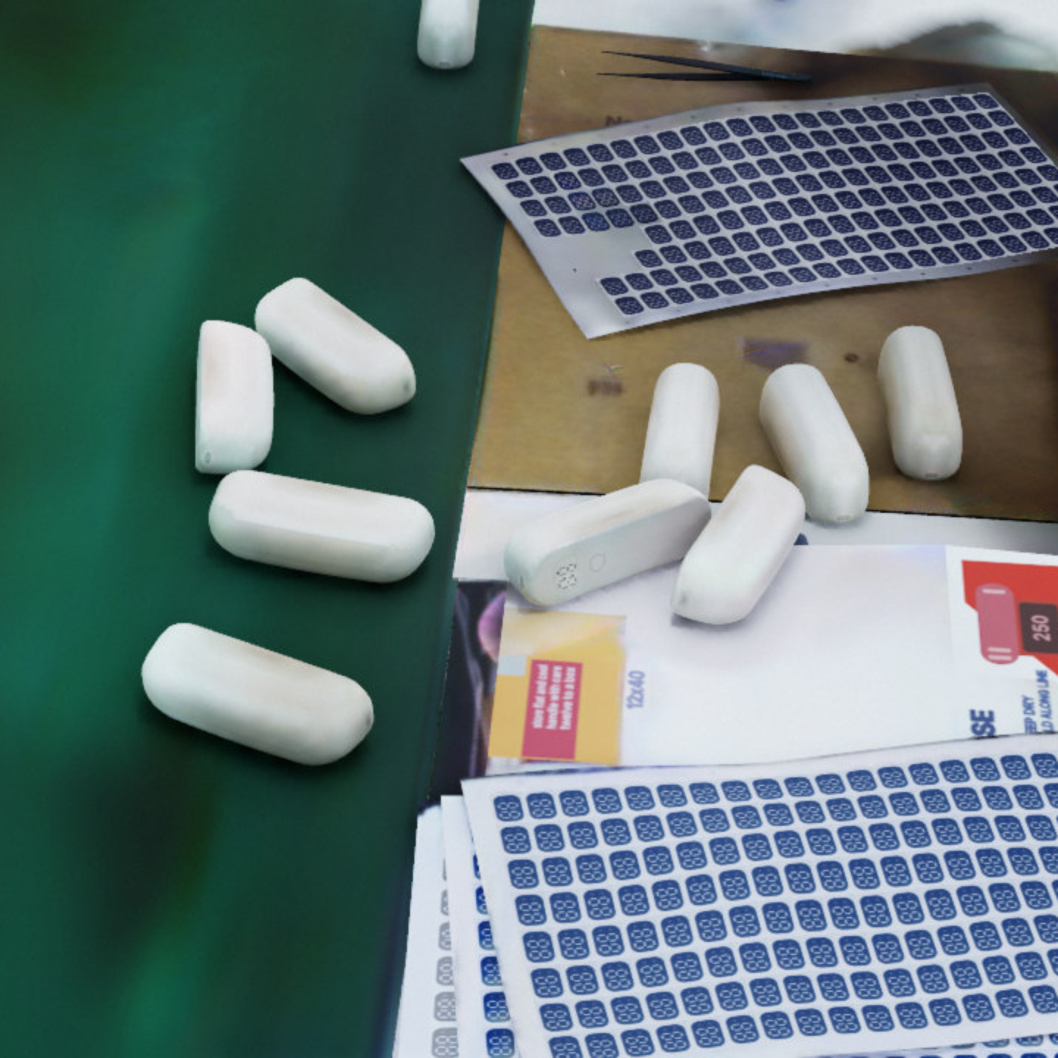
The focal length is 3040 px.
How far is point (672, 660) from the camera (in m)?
1.448
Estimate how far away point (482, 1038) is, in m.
1.234
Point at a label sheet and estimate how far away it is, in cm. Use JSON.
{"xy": [476, 1014], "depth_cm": 124.5}
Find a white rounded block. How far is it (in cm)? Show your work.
Location: (735, 537)
Endpoints: (704, 527), (774, 575)
Size in pixels = √((774 − 704)² + (575 − 527)²) = 85 px
Real size ≈ 4.2 cm
Depth = focal length × real size / size in pixels = 3040 × 4.2 / 85 = 150.2 cm
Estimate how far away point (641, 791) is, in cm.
135.9
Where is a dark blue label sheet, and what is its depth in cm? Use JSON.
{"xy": [958, 206], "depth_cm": 182.6}
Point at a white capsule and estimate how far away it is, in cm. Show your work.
Location: (648, 516)
Endpoints: (507, 577), (707, 501)
Size in pixels = √((707 − 507)² + (577 − 501)²) = 214 px
Real size ≈ 10.9 cm
Depth = focal length × real size / size in pixels = 3040 × 10.9 / 214 = 154.8 cm
